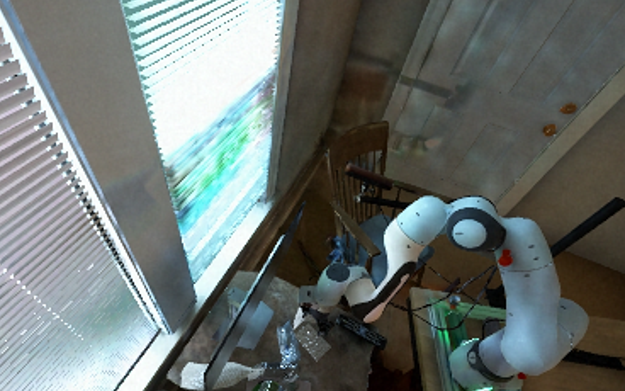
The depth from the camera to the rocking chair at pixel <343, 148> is 1.64 m.
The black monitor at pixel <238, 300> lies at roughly 1.06 m from the camera.
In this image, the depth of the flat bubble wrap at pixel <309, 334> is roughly 1.24 m.
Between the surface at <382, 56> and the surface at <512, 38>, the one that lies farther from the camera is the surface at <382, 56>.
